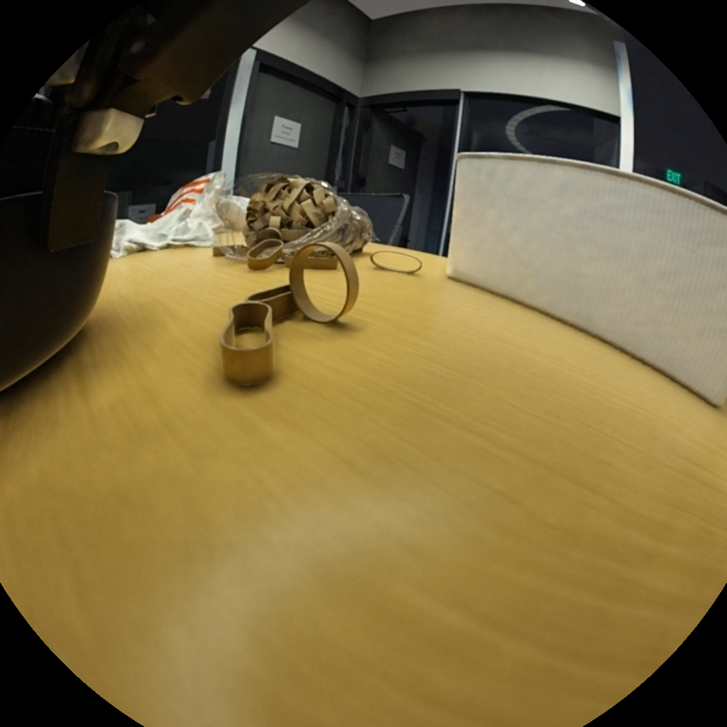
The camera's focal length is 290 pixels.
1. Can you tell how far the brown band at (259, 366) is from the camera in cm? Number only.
8.7
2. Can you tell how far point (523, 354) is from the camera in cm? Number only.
14.3
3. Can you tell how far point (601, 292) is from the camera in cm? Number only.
19.7
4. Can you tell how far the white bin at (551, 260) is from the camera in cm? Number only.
23.0
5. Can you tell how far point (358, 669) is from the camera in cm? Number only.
2.6
